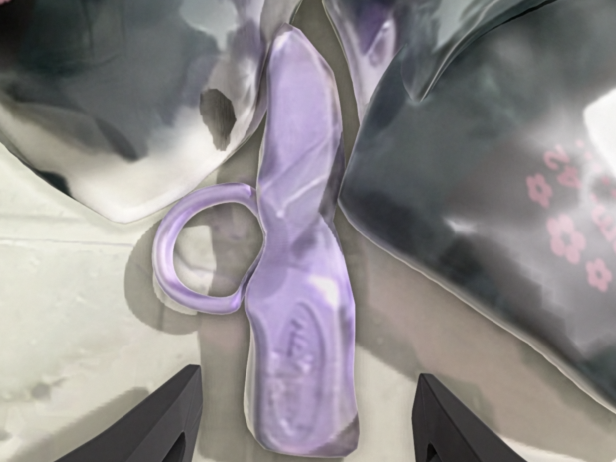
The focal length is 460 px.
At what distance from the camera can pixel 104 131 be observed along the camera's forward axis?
0.14 meters

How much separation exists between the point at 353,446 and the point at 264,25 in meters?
0.11

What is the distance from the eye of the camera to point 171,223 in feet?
0.40

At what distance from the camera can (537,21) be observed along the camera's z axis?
12.0 centimetres

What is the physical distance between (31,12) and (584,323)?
167 mm

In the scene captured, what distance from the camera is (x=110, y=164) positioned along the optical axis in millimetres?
140

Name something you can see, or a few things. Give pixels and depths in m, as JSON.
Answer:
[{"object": "purple thread snips", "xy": [292, 312], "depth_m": 0.111}]

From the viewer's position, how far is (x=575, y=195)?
109 millimetres

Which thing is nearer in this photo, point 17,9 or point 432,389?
point 432,389

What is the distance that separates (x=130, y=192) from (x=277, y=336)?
0.07 m

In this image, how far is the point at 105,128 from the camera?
0.14 m

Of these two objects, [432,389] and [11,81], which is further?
[11,81]

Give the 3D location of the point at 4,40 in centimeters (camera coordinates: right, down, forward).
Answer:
(-8.9, -5.6, 13.4)

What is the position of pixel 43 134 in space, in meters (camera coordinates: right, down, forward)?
(-0.081, -0.030, 0.141)

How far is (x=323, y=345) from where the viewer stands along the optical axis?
109mm

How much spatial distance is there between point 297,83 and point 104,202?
0.07m

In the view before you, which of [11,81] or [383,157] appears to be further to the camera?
[11,81]

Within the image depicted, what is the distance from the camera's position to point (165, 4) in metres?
0.13
